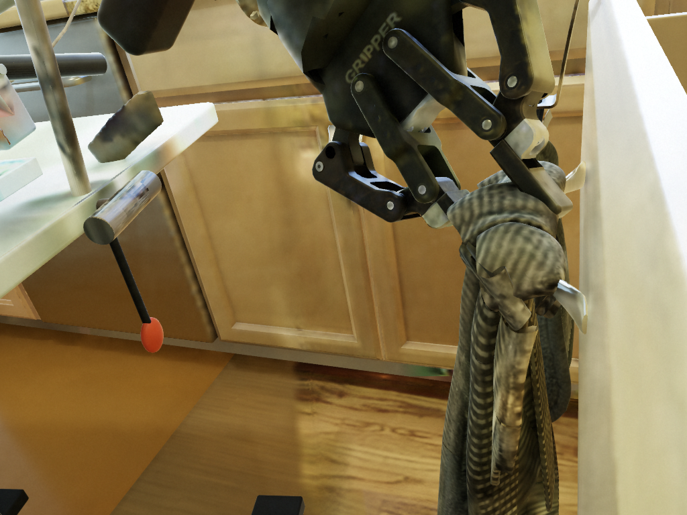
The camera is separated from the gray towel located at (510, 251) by twenty centimetres.
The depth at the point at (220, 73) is ninety-six centimetres.
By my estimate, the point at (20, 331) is one hundred seventy-nine centimetres from the camera.
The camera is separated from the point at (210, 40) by ninety-three centimetres.
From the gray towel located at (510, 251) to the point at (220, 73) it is eighty-seven centimetres.
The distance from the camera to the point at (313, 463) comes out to one hundred fourteen centimetres.
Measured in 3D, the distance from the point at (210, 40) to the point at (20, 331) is one hundred thirty-five centimetres.
